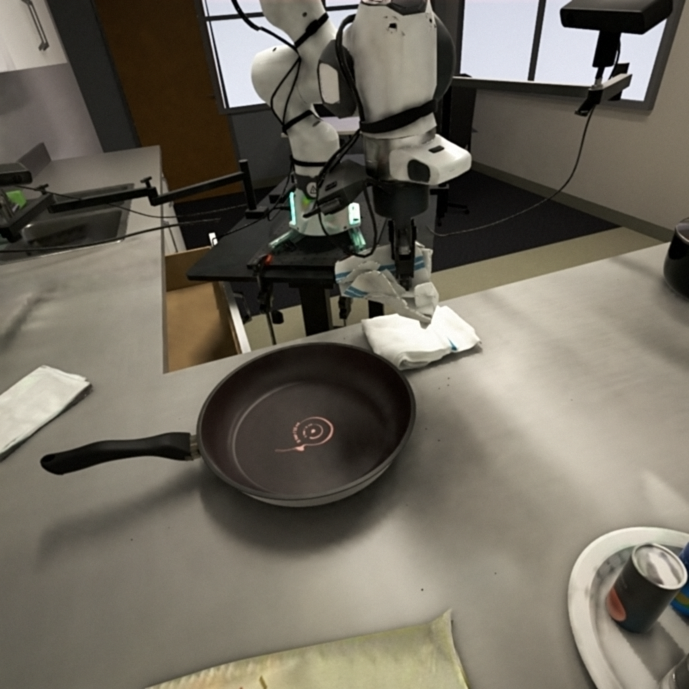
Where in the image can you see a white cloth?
(44, 382)

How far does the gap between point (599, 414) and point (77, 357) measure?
0.95 meters

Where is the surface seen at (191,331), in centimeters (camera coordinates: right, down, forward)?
(-46.3, -4.0, 131.3)

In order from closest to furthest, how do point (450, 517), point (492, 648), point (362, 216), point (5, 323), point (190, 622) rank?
point (492, 648), point (190, 622), point (450, 517), point (5, 323), point (362, 216)

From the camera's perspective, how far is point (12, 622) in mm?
472

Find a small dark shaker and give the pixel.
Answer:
[630, 609]

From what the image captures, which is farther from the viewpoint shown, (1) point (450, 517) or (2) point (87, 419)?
(2) point (87, 419)

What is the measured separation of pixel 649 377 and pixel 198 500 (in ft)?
2.35

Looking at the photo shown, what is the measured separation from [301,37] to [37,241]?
138.3cm

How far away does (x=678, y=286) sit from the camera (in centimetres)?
87.3

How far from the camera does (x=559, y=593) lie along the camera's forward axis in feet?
1.48

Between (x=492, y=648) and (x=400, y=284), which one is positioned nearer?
(x=492, y=648)

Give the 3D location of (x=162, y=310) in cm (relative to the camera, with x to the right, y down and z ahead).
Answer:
(-42.6, -8.0, 101.7)

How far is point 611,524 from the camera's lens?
20.01 inches

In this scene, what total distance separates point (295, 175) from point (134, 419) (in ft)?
2.13

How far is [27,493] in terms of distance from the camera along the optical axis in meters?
0.61

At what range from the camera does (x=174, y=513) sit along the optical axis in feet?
1.86

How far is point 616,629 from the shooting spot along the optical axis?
1.380 feet

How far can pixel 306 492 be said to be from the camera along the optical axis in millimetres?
569

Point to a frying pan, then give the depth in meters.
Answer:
[328, 431], 0.652 meters
